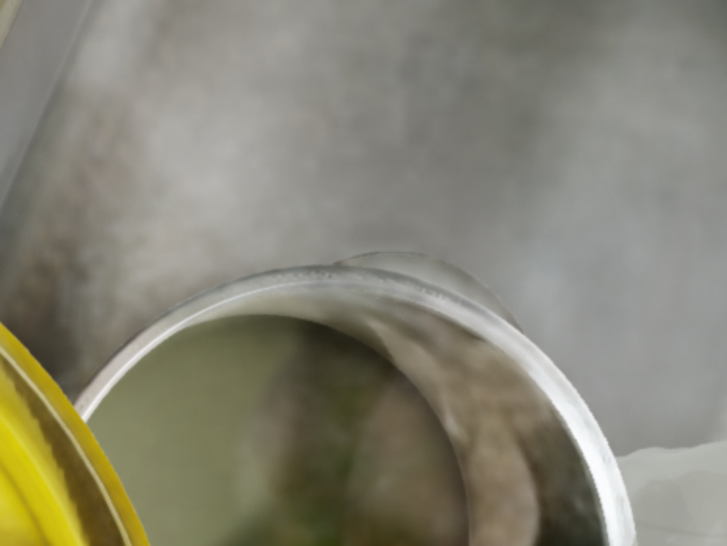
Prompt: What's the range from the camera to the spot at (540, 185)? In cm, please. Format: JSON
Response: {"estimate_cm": 35.3}

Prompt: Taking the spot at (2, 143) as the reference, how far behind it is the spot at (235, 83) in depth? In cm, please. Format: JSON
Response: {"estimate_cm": 9.4}

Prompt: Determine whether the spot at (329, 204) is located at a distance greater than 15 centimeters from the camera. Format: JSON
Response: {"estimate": true}

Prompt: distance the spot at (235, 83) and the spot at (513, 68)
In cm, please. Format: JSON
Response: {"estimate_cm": 8.9}

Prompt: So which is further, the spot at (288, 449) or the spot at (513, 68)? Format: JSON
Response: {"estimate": "spot at (513, 68)"}

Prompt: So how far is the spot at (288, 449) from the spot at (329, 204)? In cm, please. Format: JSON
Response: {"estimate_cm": 8.7}

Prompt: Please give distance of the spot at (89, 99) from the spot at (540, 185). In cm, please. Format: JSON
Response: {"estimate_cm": 14.4}

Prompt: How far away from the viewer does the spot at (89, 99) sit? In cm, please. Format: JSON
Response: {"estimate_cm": 29.5}

